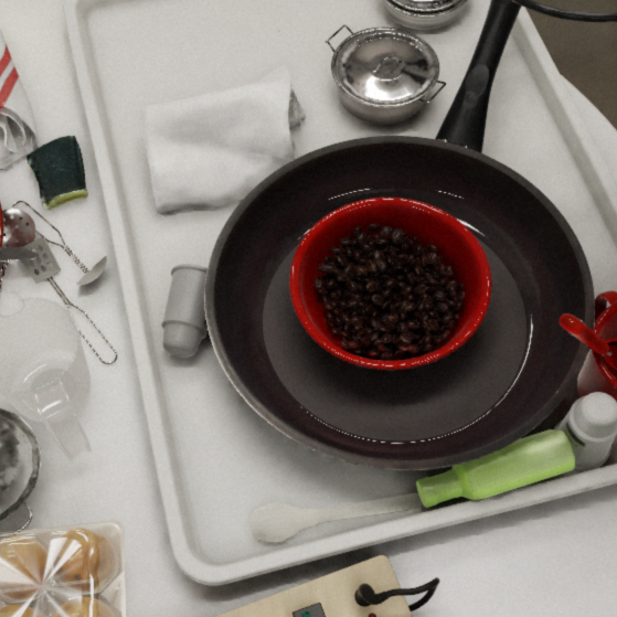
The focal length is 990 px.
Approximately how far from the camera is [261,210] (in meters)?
0.867

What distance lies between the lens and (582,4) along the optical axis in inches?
80.65

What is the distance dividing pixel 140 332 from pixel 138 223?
13.1cm

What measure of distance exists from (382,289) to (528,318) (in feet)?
0.416

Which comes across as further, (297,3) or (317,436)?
(297,3)

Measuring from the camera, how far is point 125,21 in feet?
3.404

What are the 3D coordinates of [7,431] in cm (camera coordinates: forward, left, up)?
(79.3, 24.1, -9.8)

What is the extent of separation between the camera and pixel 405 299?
837 millimetres

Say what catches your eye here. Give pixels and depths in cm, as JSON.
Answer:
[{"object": "white cloth", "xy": [213, 145], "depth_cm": 91.5}, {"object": "clear plastic measuring cup", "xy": [10, 360], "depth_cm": 82.1}, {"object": "beige spoon", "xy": [275, 521], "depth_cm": 76.8}]

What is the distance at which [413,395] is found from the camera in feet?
2.677

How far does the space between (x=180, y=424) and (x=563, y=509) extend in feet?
1.022

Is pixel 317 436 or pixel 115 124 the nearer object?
pixel 317 436

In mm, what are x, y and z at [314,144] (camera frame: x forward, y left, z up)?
(953, -5, 157)

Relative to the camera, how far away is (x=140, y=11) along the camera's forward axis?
104.4cm

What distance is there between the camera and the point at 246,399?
2.488 feet

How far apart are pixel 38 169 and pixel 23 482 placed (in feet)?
1.017

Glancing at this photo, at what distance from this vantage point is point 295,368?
0.831 meters

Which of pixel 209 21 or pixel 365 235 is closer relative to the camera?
pixel 365 235
